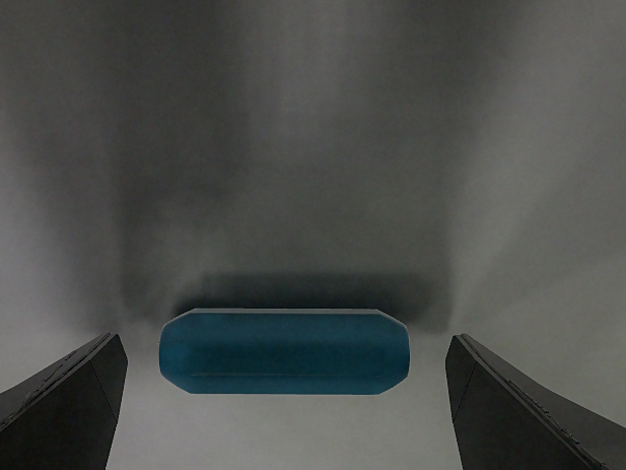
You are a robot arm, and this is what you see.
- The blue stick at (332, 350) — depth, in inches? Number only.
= 5.5
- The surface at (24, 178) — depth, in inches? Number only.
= 4.8
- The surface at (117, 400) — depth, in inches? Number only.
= 5.6
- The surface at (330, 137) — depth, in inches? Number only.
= 4.5
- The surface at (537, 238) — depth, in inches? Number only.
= 5.3
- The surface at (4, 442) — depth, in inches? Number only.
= 3.7
